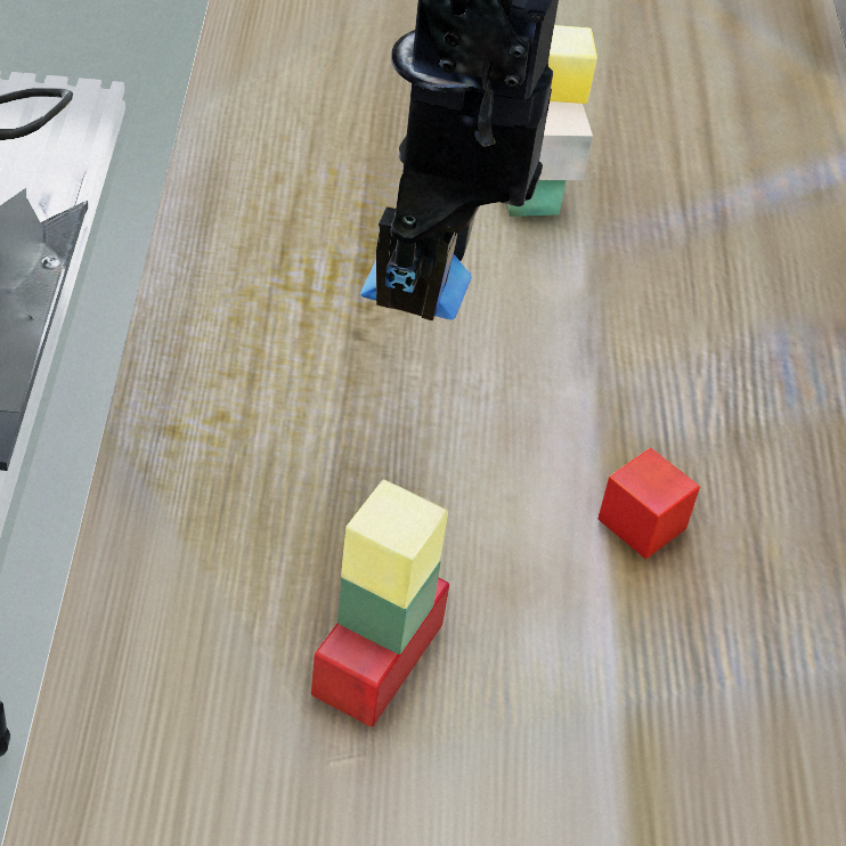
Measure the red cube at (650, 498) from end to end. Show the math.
Actual span ≈ 4.1 cm
Edge pixels: (619, 537), (677, 467)
Apparent span = √((677 - 619)² + (537 - 467)²) = 91 px
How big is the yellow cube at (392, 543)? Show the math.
Actual span ≈ 4.1 cm
Edge pixels: (369, 591), (417, 495)
Apparent span = √((417 - 369)² + (591 - 495)²) = 107 px
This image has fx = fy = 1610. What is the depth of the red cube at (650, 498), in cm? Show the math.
Distance from the camera = focal length × actual span / apparent span = 1610 × 4.1 / 91 = 72.5 cm
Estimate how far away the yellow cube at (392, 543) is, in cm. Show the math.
Distance from the camera = focal length × actual span / apparent span = 1610 × 4.1 / 107 = 61.7 cm
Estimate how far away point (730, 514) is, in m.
0.742
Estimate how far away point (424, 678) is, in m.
0.662
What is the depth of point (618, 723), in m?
0.656
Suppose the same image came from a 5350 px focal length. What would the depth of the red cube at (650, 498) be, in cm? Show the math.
Distance from the camera = focal length × actual span / apparent span = 5350 × 4.1 / 91 = 241.0 cm
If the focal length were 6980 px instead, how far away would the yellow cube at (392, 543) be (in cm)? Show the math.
Distance from the camera = focal length × actual span / apparent span = 6980 × 4.1 / 107 = 267.5 cm
